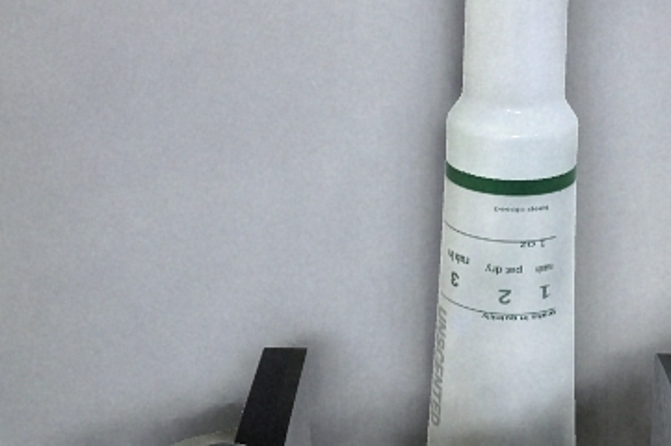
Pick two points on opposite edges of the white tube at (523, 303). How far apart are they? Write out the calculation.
Real span ≈ 2.3 cm
Opposite edges: (438, 302), (574, 304)
Apparent span = sqrt((574 - 438)^2 + (304 - 302)^2) = 136 px
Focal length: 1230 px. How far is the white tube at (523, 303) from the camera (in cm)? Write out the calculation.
Distance = focal length * real span / apparent span = 1230 * 2.3 / 136 = 20.8 cm
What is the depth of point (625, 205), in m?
0.22
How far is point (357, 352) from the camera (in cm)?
22.7
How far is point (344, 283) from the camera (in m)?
0.22
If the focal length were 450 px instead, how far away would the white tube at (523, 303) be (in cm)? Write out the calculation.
Distance = focal length * real span / apparent span = 450 * 2.3 / 136 = 7.6 cm
